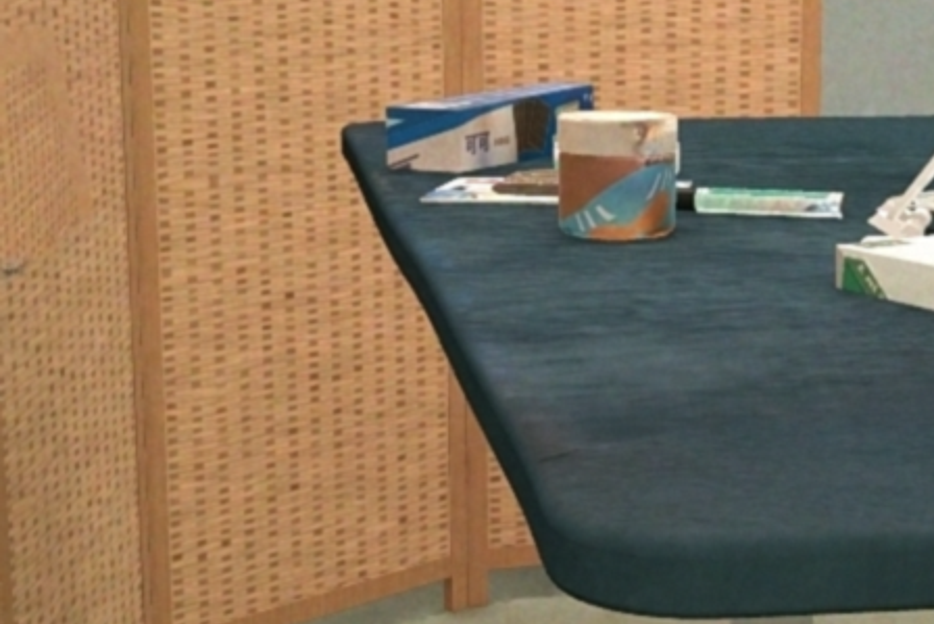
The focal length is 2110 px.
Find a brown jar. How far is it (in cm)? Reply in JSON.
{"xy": [624, 193], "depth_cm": 126.6}
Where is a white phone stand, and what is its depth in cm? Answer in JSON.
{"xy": [891, 216], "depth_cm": 120.1}
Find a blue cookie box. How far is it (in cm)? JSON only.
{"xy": [468, 140], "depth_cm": 161.5}
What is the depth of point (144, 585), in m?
2.412
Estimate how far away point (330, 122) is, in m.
2.559
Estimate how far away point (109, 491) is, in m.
2.276
